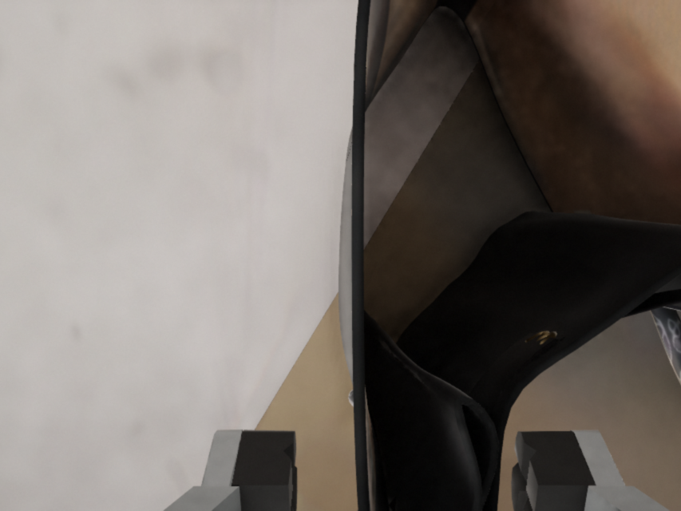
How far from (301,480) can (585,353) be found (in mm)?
168

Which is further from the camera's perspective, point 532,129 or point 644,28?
point 532,129

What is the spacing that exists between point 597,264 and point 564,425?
190mm

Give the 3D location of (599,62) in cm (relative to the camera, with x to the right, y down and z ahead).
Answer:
(9.1, -6.8, 27.7)

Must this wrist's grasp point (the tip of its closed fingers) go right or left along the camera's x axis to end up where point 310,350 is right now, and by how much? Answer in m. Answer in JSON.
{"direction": "left", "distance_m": 0.028}

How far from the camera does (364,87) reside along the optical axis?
194 millimetres

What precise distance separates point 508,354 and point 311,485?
0.672 ft

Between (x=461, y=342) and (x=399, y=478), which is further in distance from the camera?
(x=461, y=342)

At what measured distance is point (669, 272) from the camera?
21.3 centimetres

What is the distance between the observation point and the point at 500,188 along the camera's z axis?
0.426m

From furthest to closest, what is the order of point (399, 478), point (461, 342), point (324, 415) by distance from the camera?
point (324, 415) > point (461, 342) > point (399, 478)

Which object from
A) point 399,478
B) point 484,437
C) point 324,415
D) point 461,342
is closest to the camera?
point 484,437

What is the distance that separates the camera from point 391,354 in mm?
293

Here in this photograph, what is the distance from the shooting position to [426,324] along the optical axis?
38.5 centimetres

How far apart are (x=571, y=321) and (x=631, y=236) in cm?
4.2

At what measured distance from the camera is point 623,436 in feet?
1.418

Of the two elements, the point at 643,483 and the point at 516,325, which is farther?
the point at 643,483

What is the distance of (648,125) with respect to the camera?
0.890 ft

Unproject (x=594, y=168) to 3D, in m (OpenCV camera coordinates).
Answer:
(0.109, -0.037, 0.337)

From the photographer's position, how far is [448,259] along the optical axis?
424 mm

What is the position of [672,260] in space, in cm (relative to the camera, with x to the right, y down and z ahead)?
(9.3, 0.1, 21.9)

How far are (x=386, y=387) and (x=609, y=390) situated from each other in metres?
0.195

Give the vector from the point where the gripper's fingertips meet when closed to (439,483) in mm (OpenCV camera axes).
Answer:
(17, 30, 83)

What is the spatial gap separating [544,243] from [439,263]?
0.319 feet

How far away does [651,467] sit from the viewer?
0.434 meters

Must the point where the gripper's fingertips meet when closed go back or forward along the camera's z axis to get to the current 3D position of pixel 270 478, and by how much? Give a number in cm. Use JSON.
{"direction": "back", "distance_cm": 1.9}

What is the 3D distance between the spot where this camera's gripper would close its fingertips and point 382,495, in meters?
0.143
